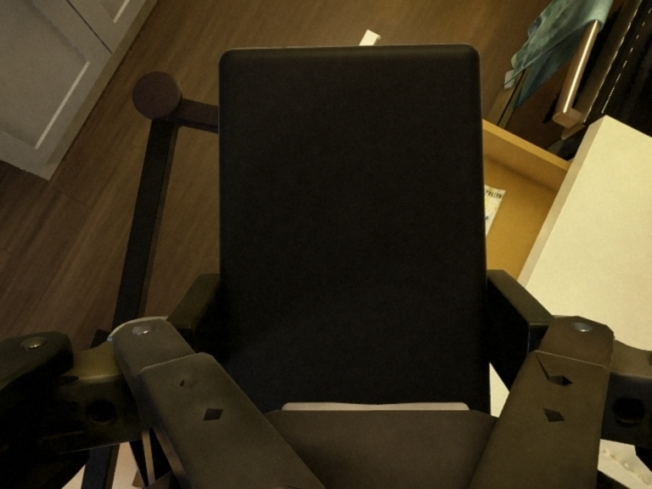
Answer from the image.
**What distance separates the spot at pixel (75, 76) from the camera? Give it in metres.**
~1.37 meters

**What distance separates the spot at pixel (20, 225) from the camera? Give it in metres.**
~1.51 meters

**What distance separates the spot at pixel (333, 413) from the camera? Give it in metres.**
~0.07 meters

**What distance separates the spot at pixel (72, 256) from the camera? Give it in metres.**
~1.50 meters

**What distance separates the spot at pixel (232, 283) from the camera? Give it in metres.**
~0.13 meters

**What distance separates the spot at pixel (48, 74) from the camera? Give it in metres.**
~1.27 meters

